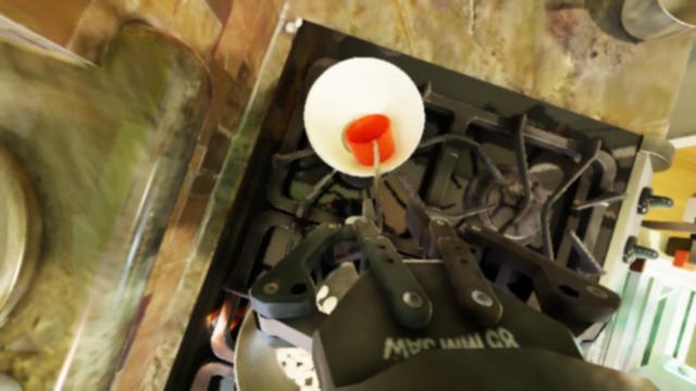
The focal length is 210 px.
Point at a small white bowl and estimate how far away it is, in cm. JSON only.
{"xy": [331, 120], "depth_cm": 24.5}
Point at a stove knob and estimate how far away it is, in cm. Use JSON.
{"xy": [648, 201], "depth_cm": 32.3}
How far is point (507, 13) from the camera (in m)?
0.332
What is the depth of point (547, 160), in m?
0.321
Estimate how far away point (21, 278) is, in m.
0.141
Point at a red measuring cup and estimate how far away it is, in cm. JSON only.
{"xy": [378, 147], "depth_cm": 21.4}
